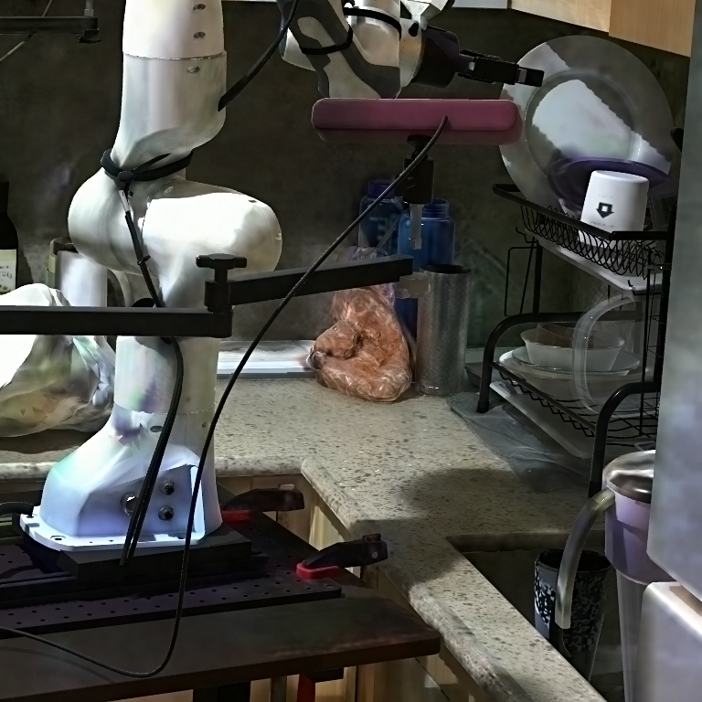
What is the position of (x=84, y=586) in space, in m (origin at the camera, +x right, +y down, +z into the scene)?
(-0.281, 0.248, 2.220)

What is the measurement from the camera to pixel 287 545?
2.46 m

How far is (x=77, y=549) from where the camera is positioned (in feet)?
7.34

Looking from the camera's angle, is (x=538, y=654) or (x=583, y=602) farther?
(x=583, y=602)

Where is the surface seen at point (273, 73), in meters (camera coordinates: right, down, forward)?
(-0.121, -0.433, 3.285)

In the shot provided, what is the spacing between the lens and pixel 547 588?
239.6 cm

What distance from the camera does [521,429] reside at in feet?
9.71

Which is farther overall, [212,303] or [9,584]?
[9,584]

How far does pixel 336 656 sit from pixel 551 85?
1.13 metres

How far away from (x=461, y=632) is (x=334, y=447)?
2.243ft

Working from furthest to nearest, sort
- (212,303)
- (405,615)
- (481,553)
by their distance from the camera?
(481,553) → (405,615) → (212,303)

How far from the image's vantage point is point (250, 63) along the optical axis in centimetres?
327.2

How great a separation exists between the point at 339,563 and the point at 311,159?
3.699 ft

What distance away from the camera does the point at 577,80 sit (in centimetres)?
299.8

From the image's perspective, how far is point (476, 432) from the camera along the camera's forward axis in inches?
115.78

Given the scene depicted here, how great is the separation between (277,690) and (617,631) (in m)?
0.43

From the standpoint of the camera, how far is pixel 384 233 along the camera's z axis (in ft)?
10.82
